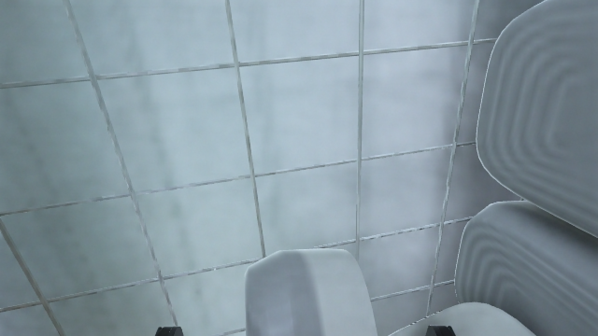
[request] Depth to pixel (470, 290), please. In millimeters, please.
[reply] 162 mm.
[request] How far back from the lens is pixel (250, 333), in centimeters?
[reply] 9.2 cm.
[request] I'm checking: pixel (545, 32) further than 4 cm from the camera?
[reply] Yes.
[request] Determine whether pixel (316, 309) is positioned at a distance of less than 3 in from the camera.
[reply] No.
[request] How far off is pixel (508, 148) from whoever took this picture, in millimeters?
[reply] 125 mm.
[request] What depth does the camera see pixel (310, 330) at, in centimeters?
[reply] 9.1 cm.
